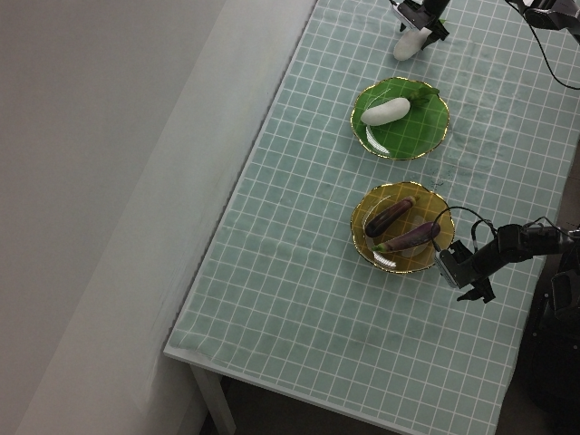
Operator: What's the depth to the dark purple eggplant near 381,222, in m? Round it.
Robot: Around 2.6 m.
Operator: From the camera, how far is the point at 335,430, in m? Round it.
Robot: Around 3.2 m.
Operator: Check which of the point at 467,176 and the point at 68,103 is farther from the camera.
Robot: The point at 467,176.
Operator: Find the distance between the point at 198,231 and the camera. Give it in m. Round it.
Robot: Around 2.6 m.
Operator: So how far is the point at 198,231 from the point at 318,160, in m? Round it.
Robot: Around 0.4 m.
Operator: Estimate the distance between the camera and the point at 318,160. Give it in m. Round it.
Robot: Around 2.7 m.
